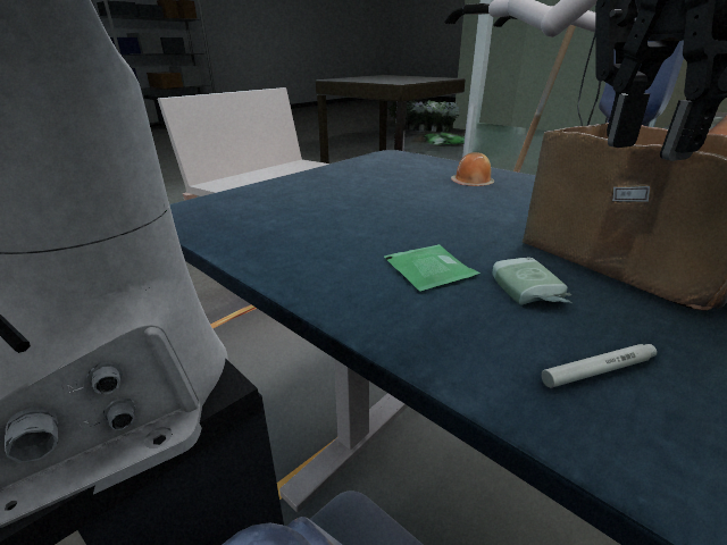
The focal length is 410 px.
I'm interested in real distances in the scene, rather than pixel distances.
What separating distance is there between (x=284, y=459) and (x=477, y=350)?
0.931 m

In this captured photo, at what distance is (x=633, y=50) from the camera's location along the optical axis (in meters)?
0.278

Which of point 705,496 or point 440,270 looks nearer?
point 705,496

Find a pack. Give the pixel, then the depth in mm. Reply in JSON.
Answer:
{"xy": [528, 282], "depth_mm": 455}

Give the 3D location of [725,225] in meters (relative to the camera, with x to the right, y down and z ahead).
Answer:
(0.350, -0.046, 0.394)

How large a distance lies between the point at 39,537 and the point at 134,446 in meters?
0.061

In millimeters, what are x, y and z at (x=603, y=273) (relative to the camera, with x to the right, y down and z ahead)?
(298, 1, 506)

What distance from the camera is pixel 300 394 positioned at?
134.6cm

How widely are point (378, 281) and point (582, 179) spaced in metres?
0.278

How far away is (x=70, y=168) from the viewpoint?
20.6 cm

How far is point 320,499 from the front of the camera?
103.4 centimetres

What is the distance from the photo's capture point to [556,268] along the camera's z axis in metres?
0.528

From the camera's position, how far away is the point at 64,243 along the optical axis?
0.218 metres

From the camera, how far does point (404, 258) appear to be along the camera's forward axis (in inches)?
21.26

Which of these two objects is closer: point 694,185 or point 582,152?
point 694,185

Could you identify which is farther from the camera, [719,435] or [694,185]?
[694,185]

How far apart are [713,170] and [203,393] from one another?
49.6cm

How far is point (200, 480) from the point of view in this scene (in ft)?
1.063

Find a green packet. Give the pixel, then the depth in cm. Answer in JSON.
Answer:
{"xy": [437, 268], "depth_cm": 51.2}
